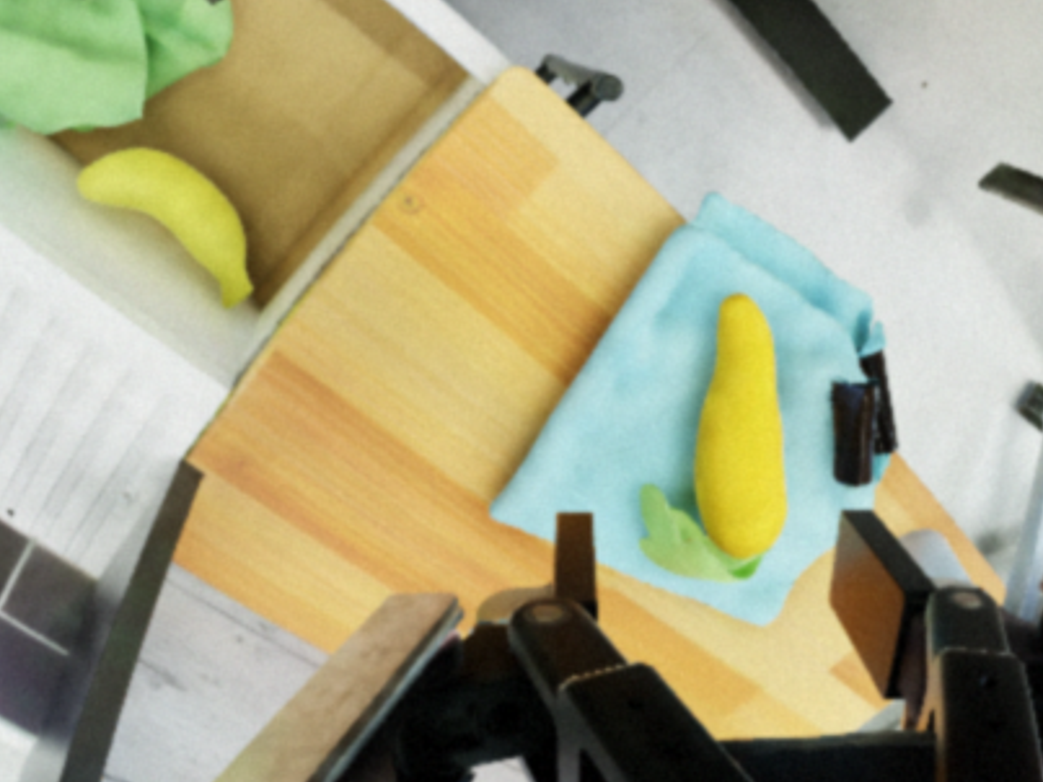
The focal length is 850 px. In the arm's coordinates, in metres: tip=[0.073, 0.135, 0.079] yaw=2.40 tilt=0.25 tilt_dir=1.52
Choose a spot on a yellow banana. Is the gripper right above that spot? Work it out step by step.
Yellow banana: pixel (115, 174)
Where the gripper would land: (573, 284)
Gap right in the image ≈ -0.186 m
Gap up in the image ≈ 0.049 m
Image right, in the arm's axes = (cos(yaw), sin(yaw)) = (cos(2.40), sin(2.40)) = (-0.737, 0.675)
Image up, in the arm's axes = (-sin(yaw), cos(yaw)) = (-0.675, -0.737)
Move = gap right × image right + gap up × image up = -0.186 × (-0.737, 0.675) + 0.049 × (-0.675, -0.737) = (0.104, -0.162) m
Goal = tip + move = (0.073, 0.135) + (0.104, -0.162) = (0.177, -0.027) m
Length of the move = √(0.104² + (-0.162)²) = 0.193 m
Lined up (within 0.02 m)? 0.193 ≥ 0.02, so no
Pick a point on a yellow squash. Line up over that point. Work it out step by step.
Yellow squash: pixel (725, 444)
Where the gripper would land: (573, 284)
Gap right in the image ≈ 0.050 m
Gap up in the image ≈ -0.052 m
Image right, in the arm's axes = (cos(yaw), sin(yaw)) = (cos(2.40), sin(2.40)) = (-0.737, 0.675)
Image up, in the arm's axes = (-sin(yaw), cos(yaw)) = (-0.675, -0.737)
Move = gap right × image right + gap up × image up = 0.050 × (-0.737, 0.675) + (-0.052) × (-0.675, -0.737) = (-0.002, 0.072) m
Goal = tip + move = (0.073, 0.135) + (-0.002, 0.072) = (0.071, 0.207) m
Length of the move = √((-0.002)² + 0.072²) = 0.072 m
Lined up before the move (within 0.02 m)? 0.072 ≥ 0.02, so no
